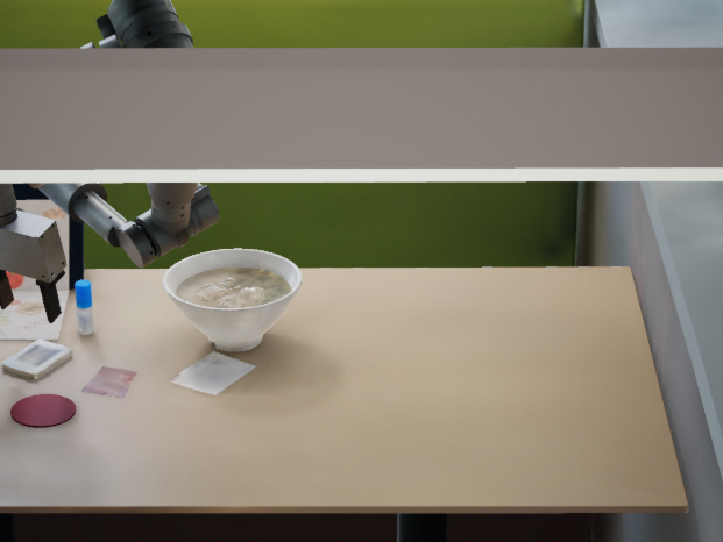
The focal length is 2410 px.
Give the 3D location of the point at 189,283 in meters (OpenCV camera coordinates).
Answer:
(-0.260, 0.018, 3.632)

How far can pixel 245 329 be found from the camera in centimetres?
353.8

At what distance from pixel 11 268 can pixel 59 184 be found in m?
0.299

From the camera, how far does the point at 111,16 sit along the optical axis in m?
2.836

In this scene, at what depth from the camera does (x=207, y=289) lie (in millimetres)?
3609

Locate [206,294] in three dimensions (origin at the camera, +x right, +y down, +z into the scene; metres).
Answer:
(-0.231, 0.036, 3.585)

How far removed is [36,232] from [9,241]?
0.167 feet

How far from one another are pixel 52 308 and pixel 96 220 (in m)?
0.389

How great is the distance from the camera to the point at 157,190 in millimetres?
2982

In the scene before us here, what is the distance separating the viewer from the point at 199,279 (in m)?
3.642

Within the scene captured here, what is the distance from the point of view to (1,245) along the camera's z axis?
3436mm

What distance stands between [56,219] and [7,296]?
0.904 ft

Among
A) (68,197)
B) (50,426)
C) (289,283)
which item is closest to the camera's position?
(68,197)

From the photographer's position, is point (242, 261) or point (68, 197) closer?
point (68, 197)

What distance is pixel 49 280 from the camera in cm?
343.1

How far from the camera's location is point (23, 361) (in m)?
3.554

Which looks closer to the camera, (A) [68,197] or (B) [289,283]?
(A) [68,197]
